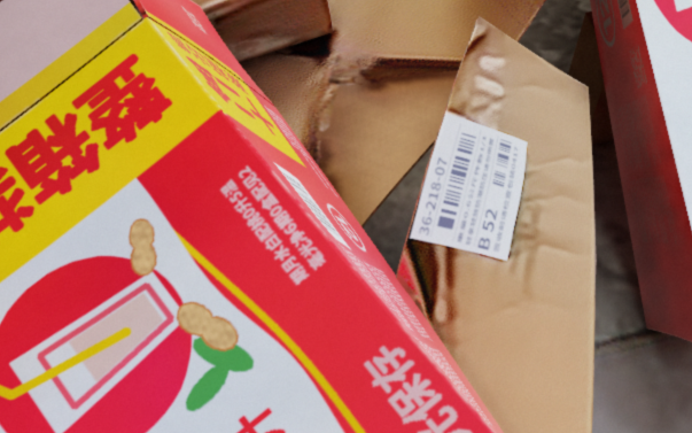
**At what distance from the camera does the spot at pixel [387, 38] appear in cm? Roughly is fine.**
71cm

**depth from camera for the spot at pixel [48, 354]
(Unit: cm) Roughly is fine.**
44cm

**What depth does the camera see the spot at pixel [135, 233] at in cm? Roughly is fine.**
46cm

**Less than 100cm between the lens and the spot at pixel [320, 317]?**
yes

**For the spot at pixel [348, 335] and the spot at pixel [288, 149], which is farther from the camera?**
the spot at pixel [288, 149]

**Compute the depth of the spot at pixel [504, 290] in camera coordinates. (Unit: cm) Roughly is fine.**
59cm

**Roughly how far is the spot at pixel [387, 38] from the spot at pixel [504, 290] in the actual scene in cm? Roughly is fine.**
22cm

